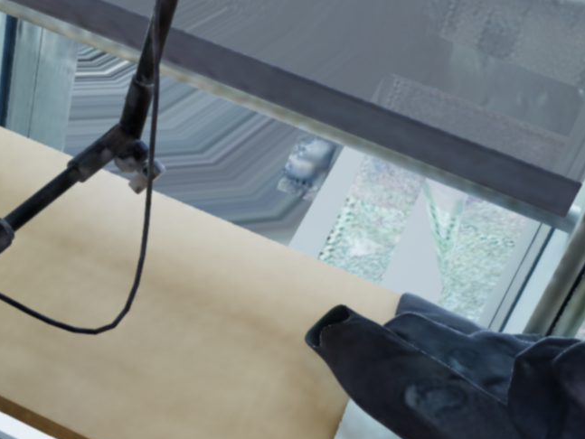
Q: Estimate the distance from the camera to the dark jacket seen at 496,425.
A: Roughly 1.15 m from the viewpoint.
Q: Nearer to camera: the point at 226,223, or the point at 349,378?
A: The point at 349,378 is closest.
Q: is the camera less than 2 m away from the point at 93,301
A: yes
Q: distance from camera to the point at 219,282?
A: 1.33 m or so.
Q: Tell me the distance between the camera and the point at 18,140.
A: Depth: 1.47 m.
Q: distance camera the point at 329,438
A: That's 1.16 m.
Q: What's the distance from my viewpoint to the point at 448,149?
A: 1.31 m from the camera.
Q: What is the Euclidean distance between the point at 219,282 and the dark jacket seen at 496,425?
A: That's roughly 0.40 m.
